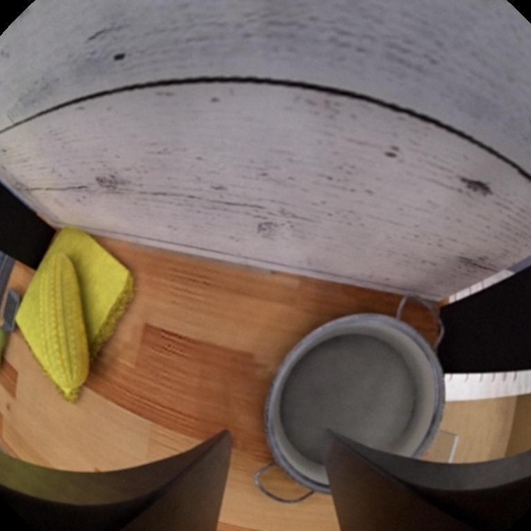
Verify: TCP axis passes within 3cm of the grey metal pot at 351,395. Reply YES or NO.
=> NO
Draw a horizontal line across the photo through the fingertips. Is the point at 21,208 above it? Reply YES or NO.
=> YES.
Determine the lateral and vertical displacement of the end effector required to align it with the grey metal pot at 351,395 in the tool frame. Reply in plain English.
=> The alignment correction needed for the grey metal pot at 351,395 in the end effector's frame is 4.5cm to the right and 1.1cm down.
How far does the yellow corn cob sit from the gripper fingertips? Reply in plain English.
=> The yellow corn cob sits 13.0cm from the gripper's fingertips.
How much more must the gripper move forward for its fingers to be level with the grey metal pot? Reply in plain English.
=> Only counting the approach direction, the grey metal pot is forward of the fingertip plane by 3.3cm.
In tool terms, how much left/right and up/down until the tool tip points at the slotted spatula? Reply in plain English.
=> You point straight at the slotted spatula after moving 25.1cm to the left and 2.4cm up.
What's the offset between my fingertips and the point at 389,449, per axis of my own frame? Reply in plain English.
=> In the end effector's own frame, reaching the point at 389,449 takes a move of 7.1cm to the right, 4.3cm down and 0.8cm forward.
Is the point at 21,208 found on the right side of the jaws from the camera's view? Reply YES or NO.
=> NO
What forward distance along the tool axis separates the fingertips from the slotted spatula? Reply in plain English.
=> The forward distance from the fingertips along the gripper's pointing direction to the slotted spatula is 5.5cm.
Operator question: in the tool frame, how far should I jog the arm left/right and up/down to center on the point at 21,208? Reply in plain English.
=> To line the gripper up with the point at 21,208 in its own frame, it should move 20.3cm to the left and 10.7cm up.
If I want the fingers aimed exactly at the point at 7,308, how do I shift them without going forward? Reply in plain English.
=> For the TCP to aim directly at the point at 7,308, the required in-plane correction is 25.5cm to the left and 2.0cm up.
